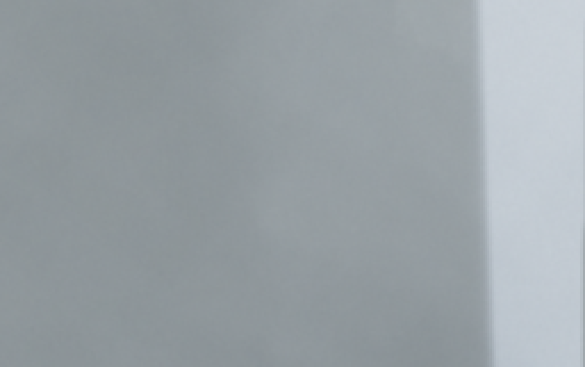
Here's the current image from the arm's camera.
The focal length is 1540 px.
Measure the surface at (463, 292) to the surface at (511, 226), straight line.
Answer: 5mm.
Compute the depth of the surface at (221, 299) in camera coordinates.
a. 133mm b. 200mm c. 88mm d. 59mm
Answer: c.
What's the camera depth reading for the surface at (442, 69)?
a. 88mm b. 138mm
Answer: a.
If I'm looking through this camera, how far away is the surface at (419, 5)?
a. 87mm b. 149mm
Answer: a.
The surface at (112, 219) is how far from the camera?
a. 49mm b. 28mm c. 87mm d. 154mm
Answer: c.
How far away from the viewer does the surface at (463, 292) sit?
a. 62mm b. 43mm c. 90mm d. 130mm
Answer: c.
what depth is the surface at (522, 169) at
a. 89mm b. 21mm c. 43mm d. 10mm
Answer: a.
